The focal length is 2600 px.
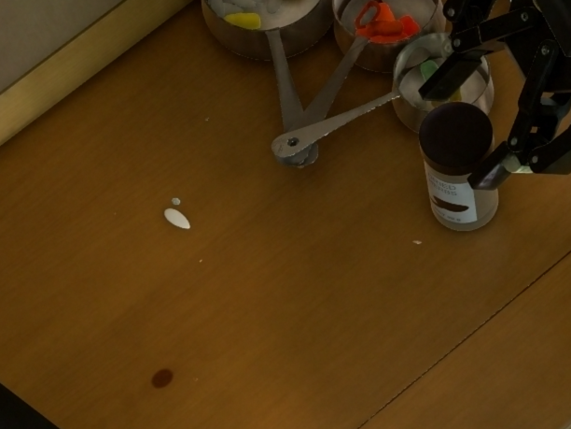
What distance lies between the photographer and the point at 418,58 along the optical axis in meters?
1.648

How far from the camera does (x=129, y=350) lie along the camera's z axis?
1.589 meters

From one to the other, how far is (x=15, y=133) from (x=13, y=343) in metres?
0.146

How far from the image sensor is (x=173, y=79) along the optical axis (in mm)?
1674

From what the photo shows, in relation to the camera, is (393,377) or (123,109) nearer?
(393,377)

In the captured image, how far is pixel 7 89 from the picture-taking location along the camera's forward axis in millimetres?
1632

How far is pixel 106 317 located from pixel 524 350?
0.258m

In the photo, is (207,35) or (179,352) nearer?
(179,352)

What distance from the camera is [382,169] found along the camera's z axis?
1.625 m

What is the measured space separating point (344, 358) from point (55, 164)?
234 mm

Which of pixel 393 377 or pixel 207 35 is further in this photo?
pixel 207 35

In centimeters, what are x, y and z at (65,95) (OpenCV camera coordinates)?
(-14.1, -7.6, 167.4)

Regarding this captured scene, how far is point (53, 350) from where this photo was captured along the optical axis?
1596 mm

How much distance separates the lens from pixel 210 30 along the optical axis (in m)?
1.679

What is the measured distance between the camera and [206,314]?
5.229 ft

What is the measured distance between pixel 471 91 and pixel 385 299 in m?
0.152

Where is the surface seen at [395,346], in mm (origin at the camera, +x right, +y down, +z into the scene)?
(66, 79, 1569)
